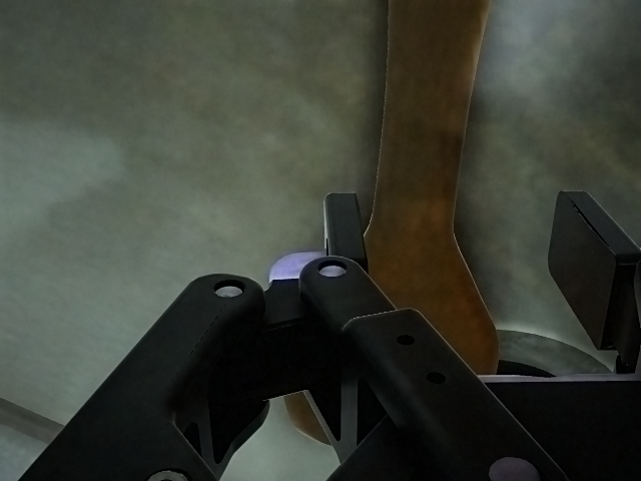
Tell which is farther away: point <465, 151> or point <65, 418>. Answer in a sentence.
Point <65, 418> is more distant.
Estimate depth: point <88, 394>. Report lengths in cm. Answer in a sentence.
Its depth is about 29.7cm.
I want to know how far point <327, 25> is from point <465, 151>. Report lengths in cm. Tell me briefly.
About 5.5cm.
